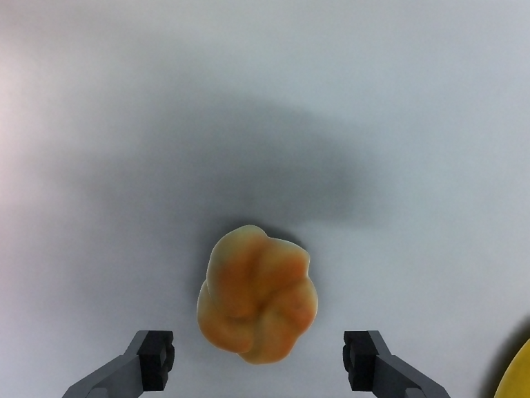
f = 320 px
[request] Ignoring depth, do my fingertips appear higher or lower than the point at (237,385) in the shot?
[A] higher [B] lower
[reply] A
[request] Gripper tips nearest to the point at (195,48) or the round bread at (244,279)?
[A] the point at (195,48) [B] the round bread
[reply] B
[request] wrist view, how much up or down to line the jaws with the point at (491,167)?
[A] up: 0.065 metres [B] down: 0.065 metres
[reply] A
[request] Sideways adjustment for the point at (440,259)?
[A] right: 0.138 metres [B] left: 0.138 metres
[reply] A
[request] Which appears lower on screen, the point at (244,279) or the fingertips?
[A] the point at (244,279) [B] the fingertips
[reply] B
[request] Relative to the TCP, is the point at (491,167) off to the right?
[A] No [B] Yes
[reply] B
